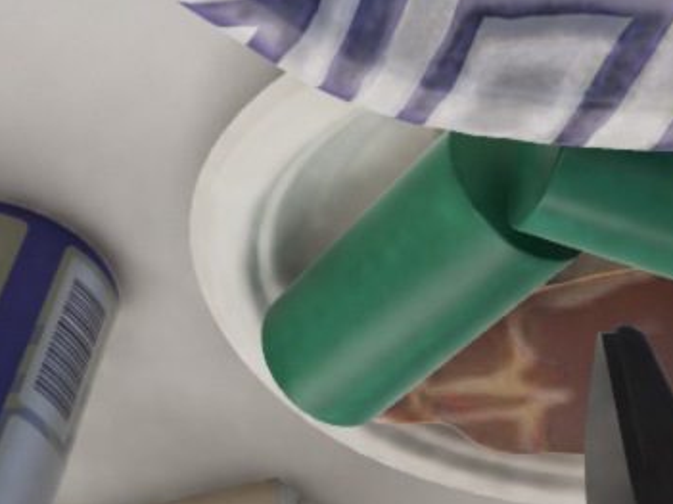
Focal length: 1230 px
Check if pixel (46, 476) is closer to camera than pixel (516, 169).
no
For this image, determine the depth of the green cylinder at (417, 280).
approximately 199 mm
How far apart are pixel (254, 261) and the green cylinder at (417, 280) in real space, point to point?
approximately 41 mm
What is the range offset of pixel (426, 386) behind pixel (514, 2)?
approximately 88 mm
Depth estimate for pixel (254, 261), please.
approximately 229 mm
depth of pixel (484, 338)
approximately 234 mm
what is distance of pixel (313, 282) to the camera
approximately 218 mm
